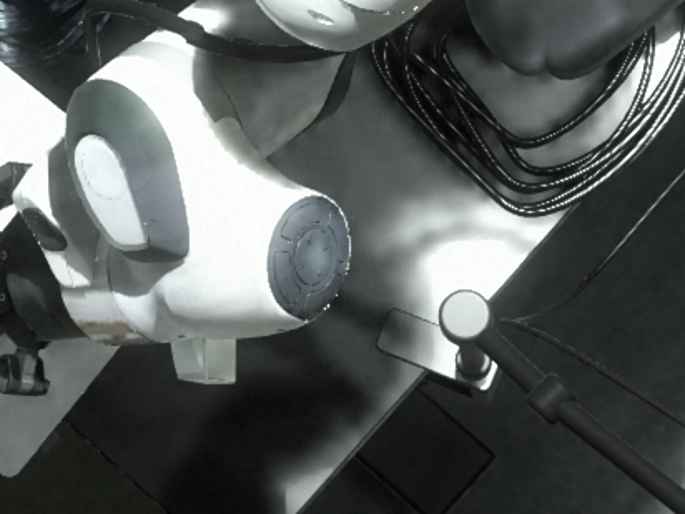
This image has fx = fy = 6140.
Can you tell how far pixel x=153, y=172 is from the camera? Answer in centimeters. Roughly is fine. Don't use digits.
Answer:
three hundred forty-two centimetres
Pixel x=87, y=471 is how far from pixel x=248, y=102? Answer in centimeters. Roughly is fine. Don't use digits.
Answer:
one hundred thirty centimetres
How much distance separates the camera from pixel x=398, y=350? Answer in centimeters. Roughly is fine. Don't use digits.
Answer:
three hundred eighty-two centimetres
Tell me by how much pixel x=87, y=471 is farther from the camera than pixel x=0, y=143. Answer in centimeters. Roughly is fine. Don't use digits.
Answer:
ninety-two centimetres
I want to know how far pixel x=248, y=102 is from the camera. Answer in centimeters. Roughly is fine. Don't use digits.
Answer:
three hundred forty-six centimetres
From the camera's point of view, is pixel x=67, y=88 more than 200 centimetres away?
Answer:
yes
i need the depth for pixel x=188, y=343
Answer in centimeters. Roughly is fine. Don't use digits.
Answer:
three hundred sixty-one centimetres
